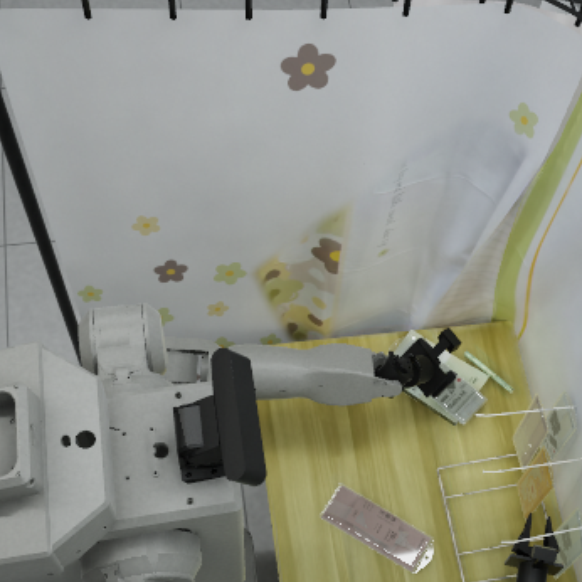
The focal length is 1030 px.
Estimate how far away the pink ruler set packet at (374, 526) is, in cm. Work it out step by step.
Physical span ≈ 24.0 cm
Edges: (329, 499), (430, 560)
Apparent span = sqrt((430 - 329)^2 + (560 - 499)^2) = 118 px
Distance from the camera = focal length * physical span / apparent span = 1030 * 24.0 / 118 = 209.5 cm
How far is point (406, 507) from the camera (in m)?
2.14
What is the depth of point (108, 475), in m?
1.24
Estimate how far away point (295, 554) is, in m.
2.06
